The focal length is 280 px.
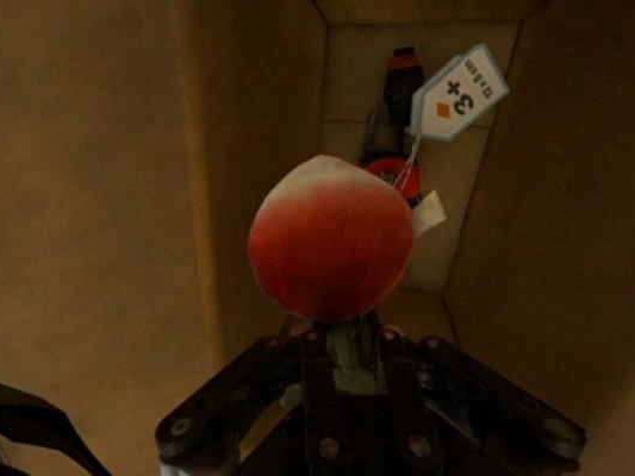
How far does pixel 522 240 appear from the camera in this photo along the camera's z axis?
218 mm

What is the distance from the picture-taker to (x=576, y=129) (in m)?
0.176

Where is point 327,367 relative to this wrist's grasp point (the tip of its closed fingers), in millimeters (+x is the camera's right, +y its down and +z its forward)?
(-12, 2, -73)

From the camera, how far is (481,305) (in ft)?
0.890

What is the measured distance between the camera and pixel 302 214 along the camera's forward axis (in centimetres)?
11.8

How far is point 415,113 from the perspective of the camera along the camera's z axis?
14.9cm

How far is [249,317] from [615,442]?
211 millimetres

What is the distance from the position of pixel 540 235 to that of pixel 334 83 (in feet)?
0.880

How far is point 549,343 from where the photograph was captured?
0.562ft

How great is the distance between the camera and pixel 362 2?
25.3 centimetres

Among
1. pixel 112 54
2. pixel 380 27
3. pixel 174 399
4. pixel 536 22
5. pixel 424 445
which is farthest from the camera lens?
pixel 380 27

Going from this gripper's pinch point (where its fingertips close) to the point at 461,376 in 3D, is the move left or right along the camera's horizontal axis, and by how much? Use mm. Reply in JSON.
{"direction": "right", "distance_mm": 41}

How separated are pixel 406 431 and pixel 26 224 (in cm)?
15.1

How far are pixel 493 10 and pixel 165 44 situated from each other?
30.5 cm

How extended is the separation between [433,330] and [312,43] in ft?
1.109

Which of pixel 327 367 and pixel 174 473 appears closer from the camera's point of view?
pixel 174 473

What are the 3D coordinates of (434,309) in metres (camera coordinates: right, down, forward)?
(0.155, 0.096, 0.369)

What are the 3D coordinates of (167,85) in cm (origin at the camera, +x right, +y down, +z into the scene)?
(-6.0, -6.1, 11.0)

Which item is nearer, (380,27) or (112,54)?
(112,54)

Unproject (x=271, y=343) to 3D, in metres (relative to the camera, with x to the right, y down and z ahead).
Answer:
(-0.021, 0.048, 0.126)

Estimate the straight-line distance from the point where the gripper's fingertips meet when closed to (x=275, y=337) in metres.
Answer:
0.059

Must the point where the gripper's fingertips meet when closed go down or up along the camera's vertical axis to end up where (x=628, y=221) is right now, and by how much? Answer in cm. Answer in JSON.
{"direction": "up", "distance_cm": 5.5}

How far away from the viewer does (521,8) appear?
0.249m

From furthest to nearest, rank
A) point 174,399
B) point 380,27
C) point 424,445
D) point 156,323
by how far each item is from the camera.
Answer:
point 380,27 > point 174,399 > point 156,323 > point 424,445

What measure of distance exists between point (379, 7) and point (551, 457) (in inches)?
13.23

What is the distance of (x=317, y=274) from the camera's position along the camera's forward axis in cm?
11.8

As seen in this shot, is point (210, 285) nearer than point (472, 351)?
Yes
